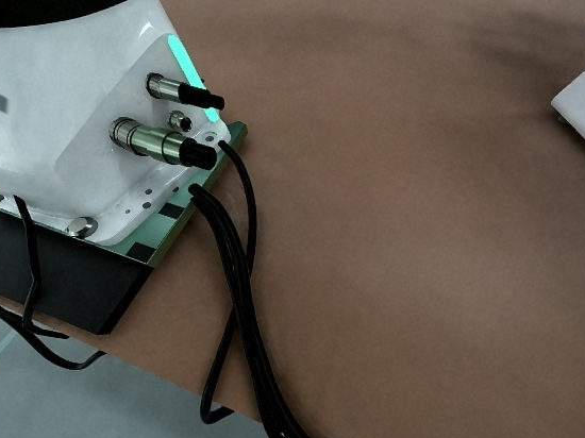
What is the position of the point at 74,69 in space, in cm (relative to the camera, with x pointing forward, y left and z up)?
(13.6, 12.7, 8.9)

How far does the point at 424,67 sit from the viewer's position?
340 mm

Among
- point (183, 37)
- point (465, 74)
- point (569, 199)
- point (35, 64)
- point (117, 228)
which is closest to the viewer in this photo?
point (35, 64)

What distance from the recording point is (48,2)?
0.12m

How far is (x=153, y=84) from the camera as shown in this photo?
0.16m

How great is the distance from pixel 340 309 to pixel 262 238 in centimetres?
9.5

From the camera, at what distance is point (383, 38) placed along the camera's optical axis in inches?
15.27

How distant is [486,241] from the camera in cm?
18.9

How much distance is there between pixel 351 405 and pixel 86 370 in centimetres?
107.4

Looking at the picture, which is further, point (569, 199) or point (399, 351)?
point (569, 199)

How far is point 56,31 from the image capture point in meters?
0.13

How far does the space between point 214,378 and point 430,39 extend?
24.48 inches

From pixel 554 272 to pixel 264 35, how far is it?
0.54 m

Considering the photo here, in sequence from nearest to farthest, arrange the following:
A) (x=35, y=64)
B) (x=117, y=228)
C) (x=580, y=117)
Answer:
(x=35, y=64), (x=117, y=228), (x=580, y=117)

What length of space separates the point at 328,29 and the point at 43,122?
1.548ft

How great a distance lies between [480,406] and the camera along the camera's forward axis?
0.13 metres

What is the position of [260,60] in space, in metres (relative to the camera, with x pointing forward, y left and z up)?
(0.349, 0.047, 0.263)

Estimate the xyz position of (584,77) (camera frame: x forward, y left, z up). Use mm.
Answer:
(235, -385, 185)

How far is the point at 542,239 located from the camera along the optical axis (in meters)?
0.19

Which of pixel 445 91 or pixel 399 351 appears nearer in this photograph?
pixel 399 351

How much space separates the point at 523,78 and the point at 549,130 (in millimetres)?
138

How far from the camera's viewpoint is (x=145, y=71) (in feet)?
0.52
